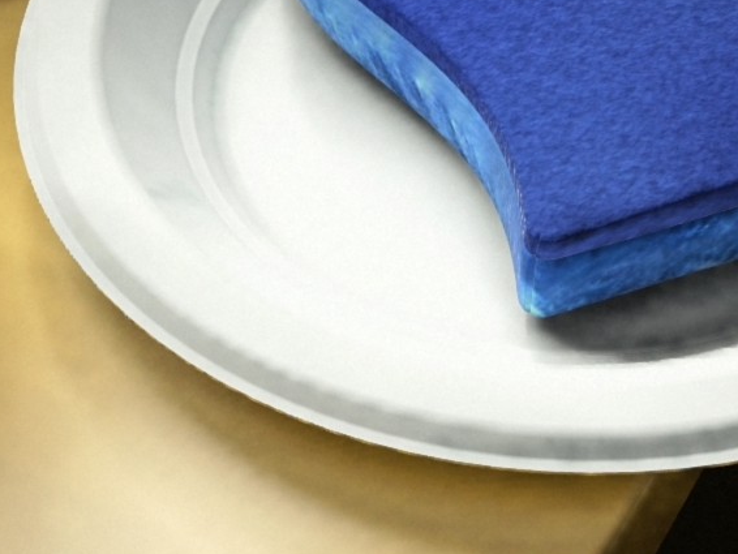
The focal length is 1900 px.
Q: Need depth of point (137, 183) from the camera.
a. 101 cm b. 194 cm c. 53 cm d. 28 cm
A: d
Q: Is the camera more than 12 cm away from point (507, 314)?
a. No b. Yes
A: b
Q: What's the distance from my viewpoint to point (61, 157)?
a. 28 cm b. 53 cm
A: a
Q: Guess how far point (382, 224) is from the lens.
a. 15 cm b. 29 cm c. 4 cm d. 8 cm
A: b
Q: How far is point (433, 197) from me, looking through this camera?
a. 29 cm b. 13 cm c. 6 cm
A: a
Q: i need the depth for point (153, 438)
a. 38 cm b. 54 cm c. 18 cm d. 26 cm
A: d
